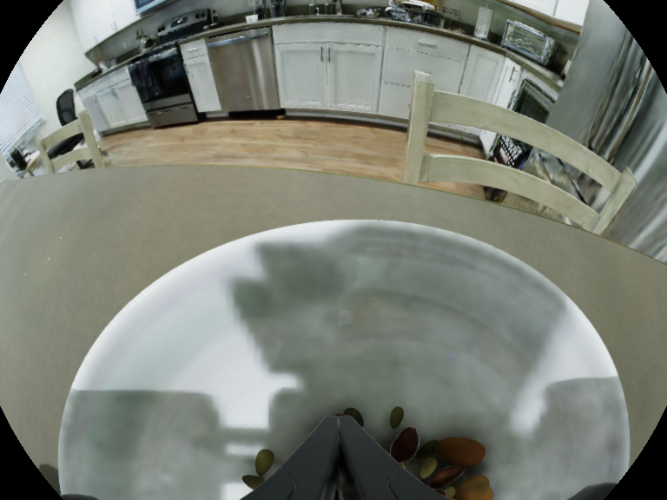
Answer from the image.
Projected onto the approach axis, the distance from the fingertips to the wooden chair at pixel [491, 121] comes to 212 millimetres.
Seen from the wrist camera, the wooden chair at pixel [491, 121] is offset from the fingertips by 237 millimetres right.
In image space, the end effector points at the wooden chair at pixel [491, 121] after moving up.
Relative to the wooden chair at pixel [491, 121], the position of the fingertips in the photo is lower.
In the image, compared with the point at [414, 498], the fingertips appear higher.
